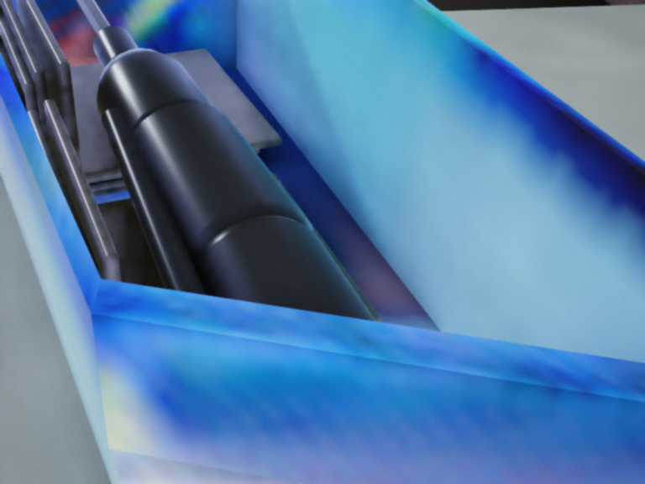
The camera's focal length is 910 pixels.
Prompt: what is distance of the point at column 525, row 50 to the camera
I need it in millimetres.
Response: 413 mm

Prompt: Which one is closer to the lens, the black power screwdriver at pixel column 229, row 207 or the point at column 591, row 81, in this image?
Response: The black power screwdriver at pixel column 229, row 207

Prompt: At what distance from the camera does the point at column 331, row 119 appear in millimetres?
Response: 298 mm

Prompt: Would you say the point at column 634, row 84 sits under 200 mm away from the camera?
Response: Nope

